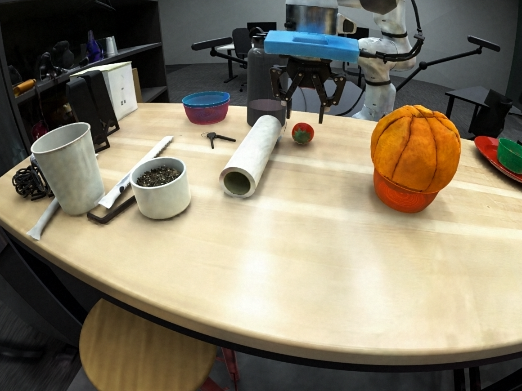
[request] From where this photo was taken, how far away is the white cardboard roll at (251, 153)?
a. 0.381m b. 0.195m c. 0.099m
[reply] a. 0.381m
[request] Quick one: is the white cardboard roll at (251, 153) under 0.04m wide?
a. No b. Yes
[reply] a. No
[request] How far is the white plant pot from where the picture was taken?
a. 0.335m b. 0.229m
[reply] a. 0.335m
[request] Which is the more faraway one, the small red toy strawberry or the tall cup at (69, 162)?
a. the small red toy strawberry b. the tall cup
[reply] a. the small red toy strawberry
